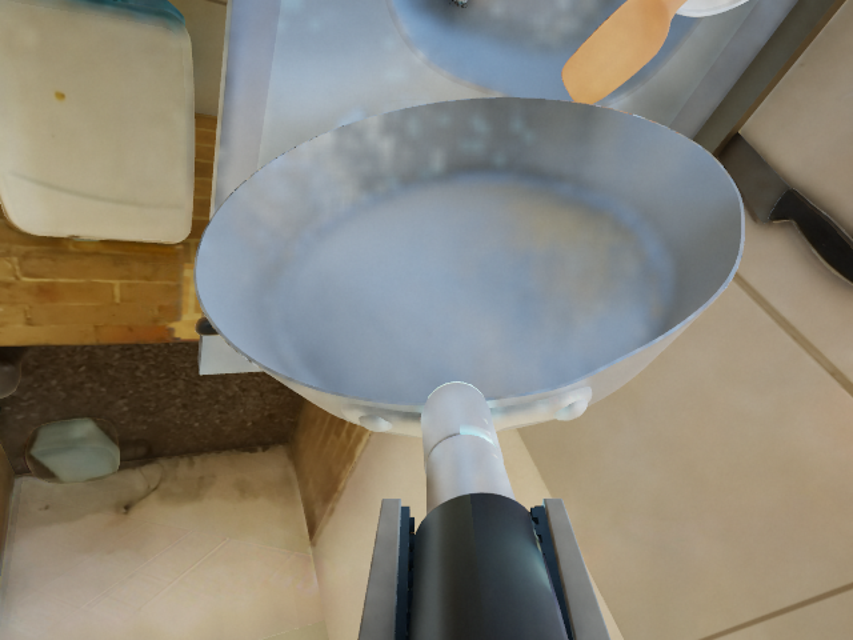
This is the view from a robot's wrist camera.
Query: What side-to-side motion aligns the claw with the orange spatula at column 617, row 56? In m, please.
Result: right 0.146
Query: how much further does the gripper need to advance to be level with the orange spatula at column 617, row 56
In m, please. Just the number.
Result: 0.393
